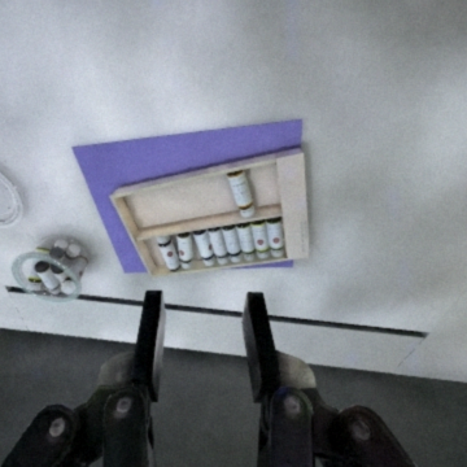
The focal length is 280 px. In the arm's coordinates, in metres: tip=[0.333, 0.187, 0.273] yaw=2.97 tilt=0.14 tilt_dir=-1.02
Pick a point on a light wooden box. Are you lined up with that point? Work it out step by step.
Light wooden box: pixel (160, 218)
Going straight down, the gripper lands at: (219, 121)
Error right in the image ≈ -0.093 m
Error up in the image ≈ -0.160 m
Image right, in the arm's axes = (cos(yaw), sin(yaw)) = (cos(2.97), sin(2.97)) = (-0.985, 0.171)
Image up, in the arm's axes = (-sin(yaw), cos(yaw)) = (-0.171, -0.985)
Move = error right · image right + error up · image up = -0.093 · (-0.985, 0.171) + (-0.160) · (-0.171, -0.985) = (0.119, 0.142) m
Target = tip + move = (0.333, 0.187) + (0.119, 0.142) = (0.452, 0.329) m
Distance to move = √(0.119² + 0.142²) = 0.185 m
Lined up (within 0.02 m)? 0.185 ≥ 0.02, so no
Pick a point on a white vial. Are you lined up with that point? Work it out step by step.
White vial: pixel (276, 227)
Going straight down, the gripper lands at: (219, 121)
Error right in the image ≈ 0.097 m
Error up in the image ≈ -0.149 m
Image right, in the arm's axes = (cos(yaw), sin(yaw)) = (cos(2.97), sin(2.97)) = (-0.985, 0.171)
Image up, in the arm's axes = (-sin(yaw), cos(yaw)) = (-0.171, -0.985)
Move = error right · image right + error up · image up = 0.097 · (-0.985, 0.171) + (-0.149) · (-0.171, -0.985) = (-0.070, 0.163) m
Target = tip + move = (0.333, 0.187) + (-0.070, 0.163) = (0.263, 0.350) m
Distance to move = √((-0.070)² + 0.163²) = 0.177 m
Lined up (within 0.02 m)? 0.177 ≥ 0.02, so no
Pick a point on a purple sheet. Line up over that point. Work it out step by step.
Purple sheet: pixel (204, 147)
Going straight down, the gripper lands at: (219, 121)
Error right in the image ≈ -0.020 m
Error up in the image ≈ -0.035 m
Image right, in the arm's axes = (cos(yaw), sin(yaw)) = (cos(2.97), sin(2.97)) = (-0.985, 0.171)
Image up, in the arm's axes = (-sin(yaw), cos(yaw)) = (-0.171, -0.985)
Move = error right · image right + error up · image up = -0.020 · (-0.985, 0.171) + (-0.035) · (-0.171, -0.985) = (0.026, 0.031) m
Target = tip + move = (0.333, 0.187) + (0.026, 0.031) = (0.359, 0.218) m
Distance to move = √(0.026² + 0.031²) = 0.040 m
Already lined up (within 0.02 m)? 0.040 ≥ 0.02, so no
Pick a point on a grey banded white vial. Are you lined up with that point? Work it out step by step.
Grey banded white vial: pixel (46, 270)
Going straight down, the gripper lands at: (219, 121)
Error right in the image ≈ -0.285 m
Error up in the image ≈ -0.235 m
Image right, in the arm's axes = (cos(yaw), sin(yaw)) = (cos(2.97), sin(2.97)) = (-0.985, 0.171)
Image up, in the arm's axes = (-sin(yaw), cos(yaw)) = (-0.171, -0.985)
Move = error right · image right + error up · image up = -0.285 · (-0.985, 0.171) + (-0.235) · (-0.171, -0.985) = (0.321, 0.183) m
Target = tip + move = (0.333, 0.187) + (0.321, 0.183) = (0.654, 0.370) m
Distance to move = √(0.321² + 0.183²) = 0.369 m
Lined up (within 0.02 m)? 0.369 ≥ 0.02, so no
